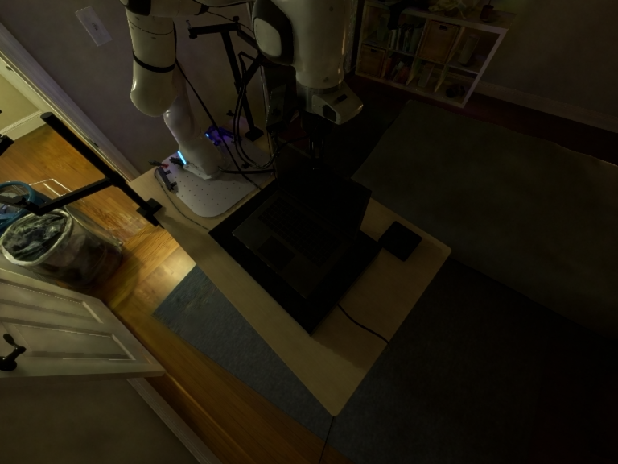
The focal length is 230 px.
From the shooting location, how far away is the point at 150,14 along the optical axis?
1.788 feet

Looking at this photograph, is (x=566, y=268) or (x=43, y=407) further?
(x=566, y=268)

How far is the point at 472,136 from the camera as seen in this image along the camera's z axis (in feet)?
5.74

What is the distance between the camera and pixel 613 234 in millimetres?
1322

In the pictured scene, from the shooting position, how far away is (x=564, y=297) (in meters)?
1.26

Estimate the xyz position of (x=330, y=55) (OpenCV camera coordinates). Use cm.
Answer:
(3.4, -27.6, 36.7)

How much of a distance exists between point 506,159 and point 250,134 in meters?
1.72

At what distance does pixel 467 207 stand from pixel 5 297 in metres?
2.40

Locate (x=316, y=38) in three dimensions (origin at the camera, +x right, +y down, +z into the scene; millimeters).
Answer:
(11, -287, 347)

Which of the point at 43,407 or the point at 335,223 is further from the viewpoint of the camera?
the point at 43,407

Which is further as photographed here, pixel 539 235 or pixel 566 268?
pixel 539 235

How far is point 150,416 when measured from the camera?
4.119 feet

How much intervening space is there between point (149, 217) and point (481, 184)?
1.88 metres

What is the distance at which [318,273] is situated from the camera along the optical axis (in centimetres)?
69.6

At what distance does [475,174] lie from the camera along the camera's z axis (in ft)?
5.13

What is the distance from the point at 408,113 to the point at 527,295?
1.52 m

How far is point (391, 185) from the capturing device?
1.54 meters

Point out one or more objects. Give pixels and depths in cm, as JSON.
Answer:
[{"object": "white panelled door", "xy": [35, 310], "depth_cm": 111.7}, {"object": "thin rectangular panel", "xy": [101, 31], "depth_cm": 110.7}, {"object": "laptop", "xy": [306, 238], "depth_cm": 74.9}]
